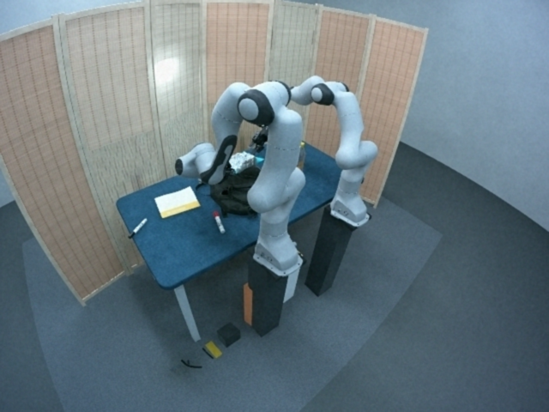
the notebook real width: 0.21 metres.
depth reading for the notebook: 1.46 metres.
